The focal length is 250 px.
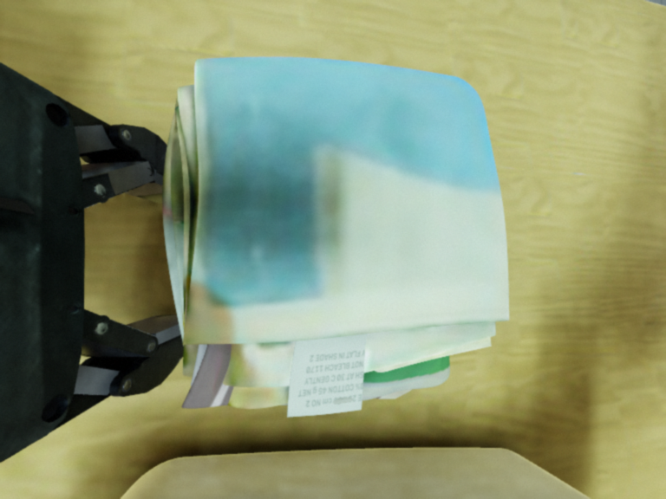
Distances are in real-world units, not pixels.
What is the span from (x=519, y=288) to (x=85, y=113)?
27.8cm

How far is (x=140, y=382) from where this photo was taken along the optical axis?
0.100 meters

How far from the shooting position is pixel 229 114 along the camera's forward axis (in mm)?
84

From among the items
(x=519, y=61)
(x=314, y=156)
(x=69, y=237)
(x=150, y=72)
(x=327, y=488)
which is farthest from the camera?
(x=519, y=61)

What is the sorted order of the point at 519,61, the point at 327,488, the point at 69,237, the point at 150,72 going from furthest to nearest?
1. the point at 519,61
2. the point at 150,72
3. the point at 327,488
4. the point at 69,237

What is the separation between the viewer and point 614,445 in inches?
8.76

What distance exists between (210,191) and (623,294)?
1.124 ft

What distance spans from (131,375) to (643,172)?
1.355ft

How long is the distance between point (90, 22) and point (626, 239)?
441mm

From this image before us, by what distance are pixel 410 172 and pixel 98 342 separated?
0.124 m

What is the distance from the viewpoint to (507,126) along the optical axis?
21.0cm

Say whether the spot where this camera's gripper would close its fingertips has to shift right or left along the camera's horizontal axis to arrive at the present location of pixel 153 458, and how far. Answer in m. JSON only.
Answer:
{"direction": "left", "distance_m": 0.019}

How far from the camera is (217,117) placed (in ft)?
0.273

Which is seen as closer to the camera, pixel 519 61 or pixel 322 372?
pixel 322 372

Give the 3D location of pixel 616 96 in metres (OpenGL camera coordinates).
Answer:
(0.262, 0.142, -0.235)

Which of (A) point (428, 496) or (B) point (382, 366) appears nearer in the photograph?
(B) point (382, 366)

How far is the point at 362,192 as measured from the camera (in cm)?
9.6

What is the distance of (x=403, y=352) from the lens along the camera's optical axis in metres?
0.102

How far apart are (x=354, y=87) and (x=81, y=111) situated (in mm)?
94

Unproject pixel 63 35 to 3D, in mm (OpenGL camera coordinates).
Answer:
(-158, 126, -149)

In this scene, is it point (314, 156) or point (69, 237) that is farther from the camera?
point (314, 156)

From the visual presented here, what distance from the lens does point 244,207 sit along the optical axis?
0.089 m

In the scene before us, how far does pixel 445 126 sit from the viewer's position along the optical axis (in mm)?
102

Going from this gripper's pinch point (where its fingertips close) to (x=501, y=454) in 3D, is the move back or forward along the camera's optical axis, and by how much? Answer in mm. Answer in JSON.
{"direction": "forward", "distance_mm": 28}

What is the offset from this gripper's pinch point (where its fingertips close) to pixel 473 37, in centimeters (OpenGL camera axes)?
(20.2, 17.7, -5.3)

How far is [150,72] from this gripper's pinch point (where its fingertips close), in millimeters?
118

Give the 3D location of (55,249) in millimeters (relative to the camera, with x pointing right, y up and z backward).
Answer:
(-66, 0, -61)
